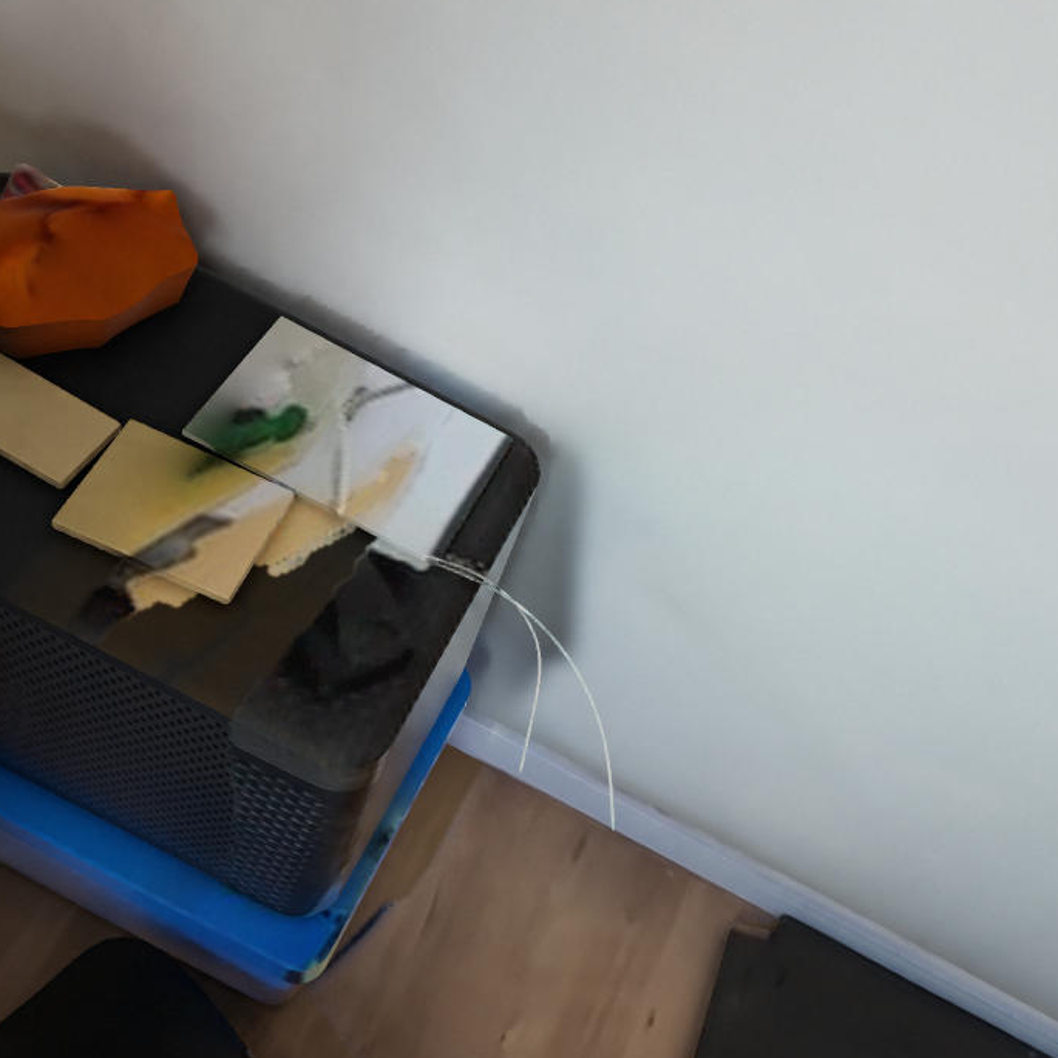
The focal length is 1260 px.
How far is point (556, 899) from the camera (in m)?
1.284
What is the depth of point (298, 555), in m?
0.804
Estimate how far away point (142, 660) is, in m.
0.740
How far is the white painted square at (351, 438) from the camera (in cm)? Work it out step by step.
Real size ≈ 18.6 cm
Edges: (230, 374), (473, 502)
Size in the image = √((473 - 230)² + (502 - 374)²) = 275 px
Depth = focal length · real size / size in the image = 1260 · 18.6 / 275 = 85.2 cm
